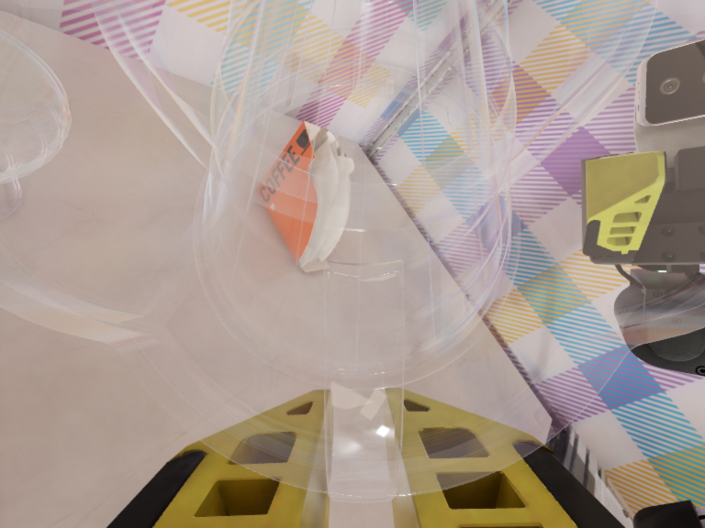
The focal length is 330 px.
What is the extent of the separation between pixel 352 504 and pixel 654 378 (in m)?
0.583

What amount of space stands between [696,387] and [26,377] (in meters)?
0.814

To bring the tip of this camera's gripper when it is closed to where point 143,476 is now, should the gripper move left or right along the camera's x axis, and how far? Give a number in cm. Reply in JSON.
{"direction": "left", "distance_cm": 12.3}

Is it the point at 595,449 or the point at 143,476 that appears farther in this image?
the point at 595,449

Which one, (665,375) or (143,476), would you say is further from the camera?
(665,375)

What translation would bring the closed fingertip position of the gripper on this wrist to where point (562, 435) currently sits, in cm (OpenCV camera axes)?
(39.7, 28.9, 54.4)

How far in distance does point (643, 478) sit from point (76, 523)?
797 millimetres

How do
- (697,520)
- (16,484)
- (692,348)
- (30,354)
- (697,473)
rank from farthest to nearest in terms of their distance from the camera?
(697,473) → (697,520) → (692,348) → (30,354) → (16,484)

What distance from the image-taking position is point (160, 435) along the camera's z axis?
8.31 inches

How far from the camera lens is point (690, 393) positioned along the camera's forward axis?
0.533 m

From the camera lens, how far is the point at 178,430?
219 millimetres

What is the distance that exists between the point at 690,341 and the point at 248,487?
0.325 m

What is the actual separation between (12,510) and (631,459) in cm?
80.9

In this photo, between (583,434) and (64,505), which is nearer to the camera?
(64,505)

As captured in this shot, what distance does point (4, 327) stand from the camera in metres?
0.193

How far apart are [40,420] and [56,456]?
0.071 ft

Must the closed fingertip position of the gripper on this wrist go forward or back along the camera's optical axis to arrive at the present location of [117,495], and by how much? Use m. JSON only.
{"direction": "forward", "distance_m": 0.092}

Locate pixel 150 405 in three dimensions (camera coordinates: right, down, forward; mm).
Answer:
(-131, 92, 217)

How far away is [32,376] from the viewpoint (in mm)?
189

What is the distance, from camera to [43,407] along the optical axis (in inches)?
7.26

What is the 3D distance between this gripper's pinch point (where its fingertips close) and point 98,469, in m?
0.185

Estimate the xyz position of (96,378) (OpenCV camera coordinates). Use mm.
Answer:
(-159, 71, 208)

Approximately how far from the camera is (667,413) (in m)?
0.552

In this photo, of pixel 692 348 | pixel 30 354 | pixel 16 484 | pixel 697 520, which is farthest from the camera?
pixel 697 520

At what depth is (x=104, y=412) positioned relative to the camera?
200mm

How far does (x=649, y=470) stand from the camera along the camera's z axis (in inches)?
22.49

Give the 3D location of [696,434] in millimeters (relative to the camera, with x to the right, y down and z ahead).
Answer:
(548, 271, 533)
